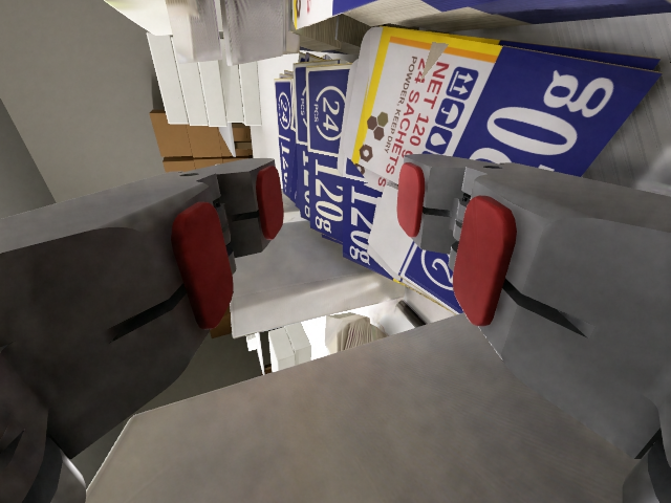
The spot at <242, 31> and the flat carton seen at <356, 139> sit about 0.112 m from each other.
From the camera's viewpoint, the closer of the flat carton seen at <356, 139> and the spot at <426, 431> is the spot at <426, 431>.
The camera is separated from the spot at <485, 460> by 0.074 m.
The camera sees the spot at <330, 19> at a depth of 0.202 m.
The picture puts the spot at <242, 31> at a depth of 0.189 m.
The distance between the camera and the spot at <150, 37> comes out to 0.722 m.
